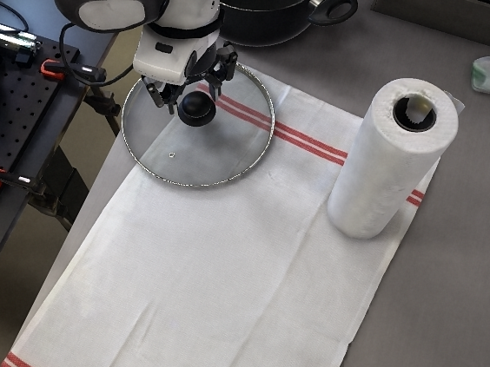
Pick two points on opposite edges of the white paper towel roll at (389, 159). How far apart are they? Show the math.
Actual size ≈ 8.7 cm
Opposite edges: (353, 142), (422, 176)
Apparent size = √((422 − 353)² + (176 − 142)²) = 77 px
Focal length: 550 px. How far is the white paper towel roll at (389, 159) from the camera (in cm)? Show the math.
Depth = focal length × actual size ÷ apparent size = 550 × 8.7 ÷ 77 = 62.1 cm
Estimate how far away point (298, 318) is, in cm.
77.7
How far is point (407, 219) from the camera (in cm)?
83.2
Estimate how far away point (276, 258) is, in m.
0.813
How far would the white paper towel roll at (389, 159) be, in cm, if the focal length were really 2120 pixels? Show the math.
Depth = focal length × actual size ÷ apparent size = 2120 × 8.7 ÷ 77 = 239.5 cm
